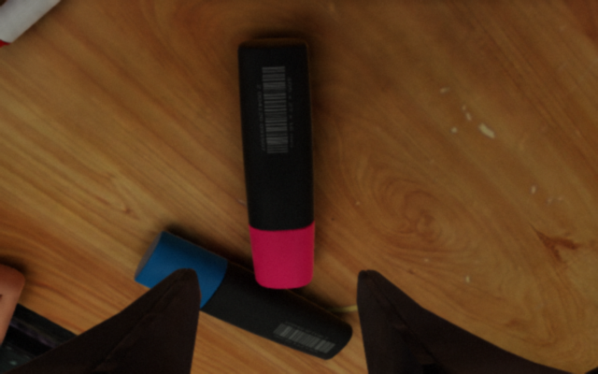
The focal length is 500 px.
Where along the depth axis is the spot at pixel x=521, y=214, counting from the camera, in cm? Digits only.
22.3
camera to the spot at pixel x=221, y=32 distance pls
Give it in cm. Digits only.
17.5
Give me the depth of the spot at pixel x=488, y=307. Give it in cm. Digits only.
25.3
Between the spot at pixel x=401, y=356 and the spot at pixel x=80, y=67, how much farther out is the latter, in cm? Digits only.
8.8
